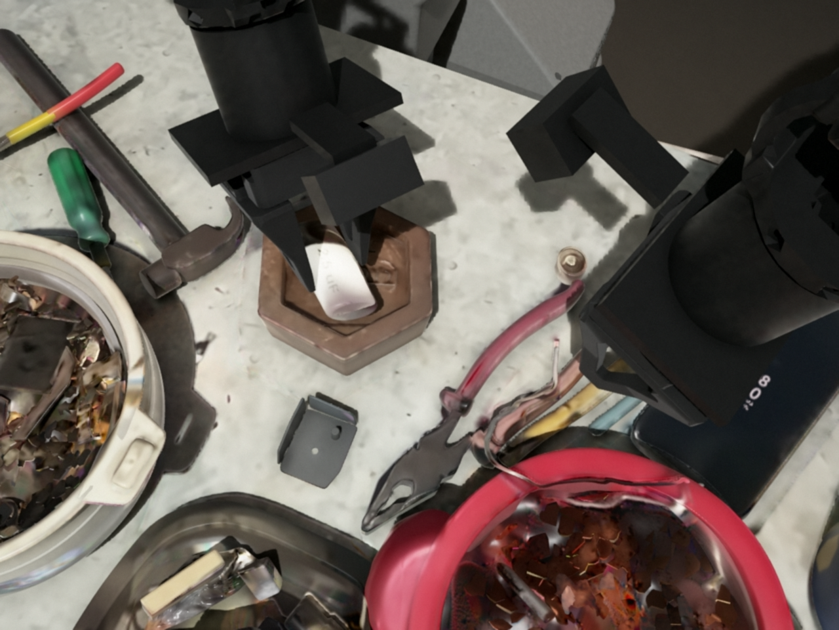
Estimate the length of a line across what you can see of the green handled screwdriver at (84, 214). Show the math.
Real size ≈ 2.1 cm
Opposite edges: (68, 221), (100, 209)
Size in pixels = √((100 - 68)² + (221 - 209)²) = 34 px
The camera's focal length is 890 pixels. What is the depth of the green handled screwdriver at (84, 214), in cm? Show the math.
Distance from the camera = focal length × real size / size in pixels = 890 × 2.1 / 34 = 55.0 cm
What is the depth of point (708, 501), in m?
0.446
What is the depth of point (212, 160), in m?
0.415
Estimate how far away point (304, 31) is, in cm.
40.2
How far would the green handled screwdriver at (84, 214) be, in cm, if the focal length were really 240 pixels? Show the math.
Distance from the camera = focal length × real size / size in pixels = 240 × 2.1 / 34 = 14.8 cm
